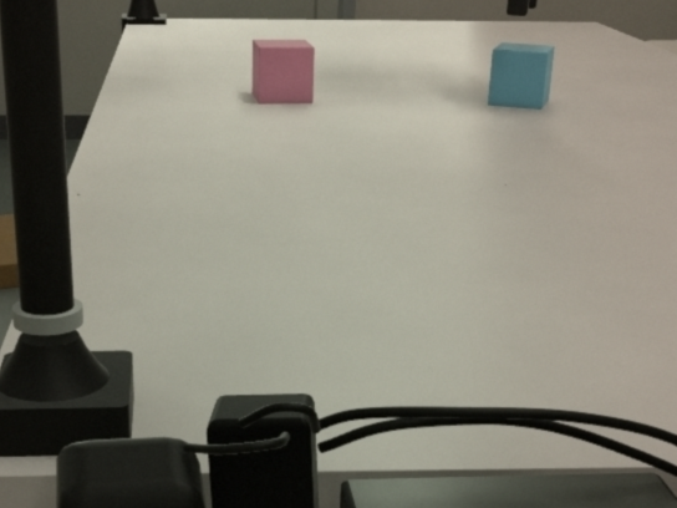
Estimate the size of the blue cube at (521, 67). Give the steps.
True span ≈ 7.4 cm
Endpoints: (518, 108), (523, 43)
Apparent span = √((523 - 518)² + (108 - 43)²) = 65 px
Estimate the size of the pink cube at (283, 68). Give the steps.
True span ≈ 7.2 cm
Endpoints: (283, 39), (283, 103)
Apparent span = 103 - 39 = 64 px
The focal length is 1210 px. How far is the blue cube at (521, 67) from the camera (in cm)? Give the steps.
Depth = focal length × true span / apparent span = 1210 × 7.4 / 65 = 137.8 cm
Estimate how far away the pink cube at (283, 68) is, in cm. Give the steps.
Depth = focal length × true span / apparent span = 1210 × 7.2 / 64 = 136.1 cm
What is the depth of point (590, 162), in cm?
110.1
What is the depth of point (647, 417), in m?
0.599
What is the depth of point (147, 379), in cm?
63.2
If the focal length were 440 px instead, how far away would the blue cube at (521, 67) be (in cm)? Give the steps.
Depth = focal length × true span / apparent span = 440 × 7.4 / 65 = 50.1 cm
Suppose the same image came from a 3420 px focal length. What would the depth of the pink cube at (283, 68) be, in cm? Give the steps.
Depth = focal length × true span / apparent span = 3420 × 7.2 / 64 = 384.8 cm
